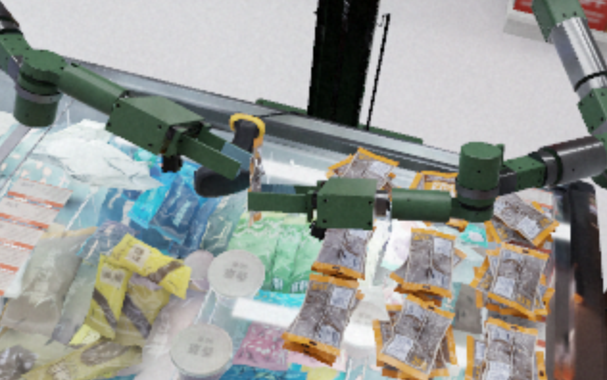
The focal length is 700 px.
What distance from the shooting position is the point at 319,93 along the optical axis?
1.846m

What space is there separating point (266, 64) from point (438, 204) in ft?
5.870

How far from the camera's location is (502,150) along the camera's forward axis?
89.0 cm

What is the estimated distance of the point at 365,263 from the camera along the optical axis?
105.9 centimetres

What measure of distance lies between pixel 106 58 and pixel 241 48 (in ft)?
1.534

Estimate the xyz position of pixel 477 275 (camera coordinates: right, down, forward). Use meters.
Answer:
(0.267, 0.131, 1.053)

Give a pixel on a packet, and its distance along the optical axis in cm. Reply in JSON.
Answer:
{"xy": [511, 288], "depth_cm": 100.9}

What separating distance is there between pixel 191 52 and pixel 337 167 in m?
1.566

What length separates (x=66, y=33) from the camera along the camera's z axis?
8.604ft

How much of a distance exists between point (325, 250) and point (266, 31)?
1816mm

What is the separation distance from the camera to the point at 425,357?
0.942m

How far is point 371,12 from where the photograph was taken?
157.4 cm

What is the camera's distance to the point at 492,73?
2664 mm

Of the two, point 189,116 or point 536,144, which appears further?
point 536,144

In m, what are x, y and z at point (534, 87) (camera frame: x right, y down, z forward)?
(0.902, -0.401, 2.630)

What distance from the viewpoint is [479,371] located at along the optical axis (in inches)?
37.72

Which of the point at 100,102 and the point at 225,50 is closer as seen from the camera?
the point at 100,102

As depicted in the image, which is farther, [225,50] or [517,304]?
[225,50]
